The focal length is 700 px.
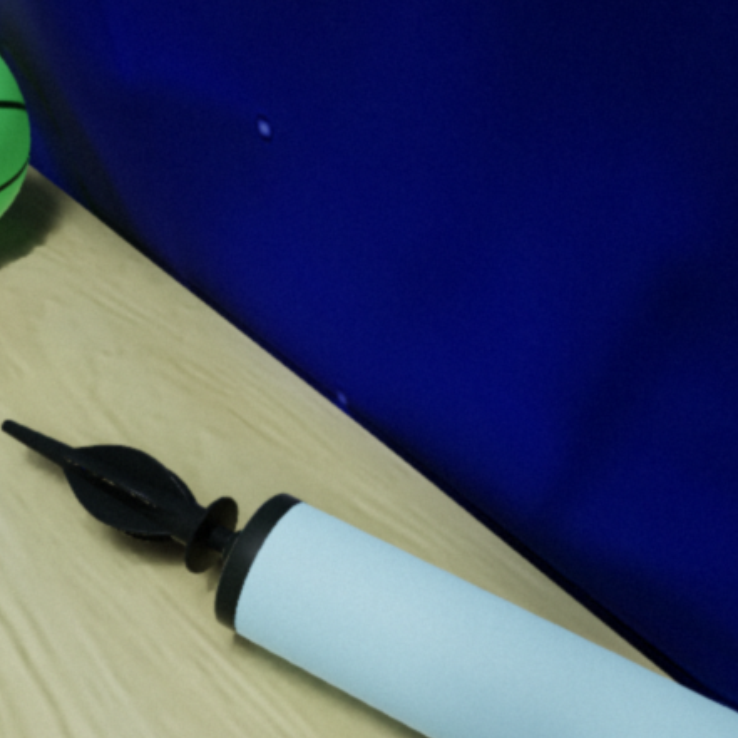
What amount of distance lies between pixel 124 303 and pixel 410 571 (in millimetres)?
245

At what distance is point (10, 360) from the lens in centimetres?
35.0

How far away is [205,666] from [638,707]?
143mm

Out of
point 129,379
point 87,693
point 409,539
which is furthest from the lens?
point 129,379

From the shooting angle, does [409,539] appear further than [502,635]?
Yes

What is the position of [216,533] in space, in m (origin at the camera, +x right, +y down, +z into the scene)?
(-0.056, 0.060, 0.250)

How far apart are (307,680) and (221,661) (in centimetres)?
3.2

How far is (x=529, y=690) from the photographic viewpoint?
198 millimetres

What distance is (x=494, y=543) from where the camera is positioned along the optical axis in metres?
0.29

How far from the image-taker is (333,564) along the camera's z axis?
0.721 ft

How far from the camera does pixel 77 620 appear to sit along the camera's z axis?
0.825ft

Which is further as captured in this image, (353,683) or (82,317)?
(82,317)

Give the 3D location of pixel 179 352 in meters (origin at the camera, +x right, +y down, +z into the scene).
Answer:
(-0.099, -0.008, 0.362)

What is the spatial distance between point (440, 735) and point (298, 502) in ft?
0.29

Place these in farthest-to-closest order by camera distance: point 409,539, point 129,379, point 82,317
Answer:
point 82,317 → point 129,379 → point 409,539

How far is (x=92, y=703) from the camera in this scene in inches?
9.04

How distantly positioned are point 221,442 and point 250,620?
0.11 m

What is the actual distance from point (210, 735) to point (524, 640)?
0.11m

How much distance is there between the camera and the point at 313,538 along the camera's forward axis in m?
0.23

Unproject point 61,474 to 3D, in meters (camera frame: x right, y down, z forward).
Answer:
(-0.137, 0.047, 0.300)

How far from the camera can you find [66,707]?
22.8 centimetres

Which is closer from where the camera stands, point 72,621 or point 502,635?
point 502,635

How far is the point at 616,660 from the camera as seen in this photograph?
212 mm
